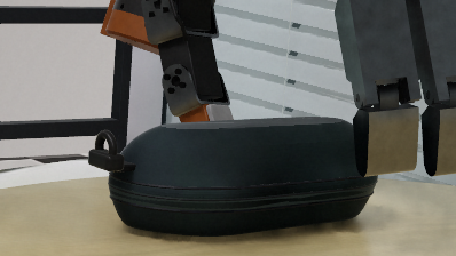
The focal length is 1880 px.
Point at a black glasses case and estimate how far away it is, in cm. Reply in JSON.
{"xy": [282, 165], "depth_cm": 101.7}
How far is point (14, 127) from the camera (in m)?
2.873
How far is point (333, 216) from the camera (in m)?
1.052
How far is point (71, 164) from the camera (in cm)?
279.2
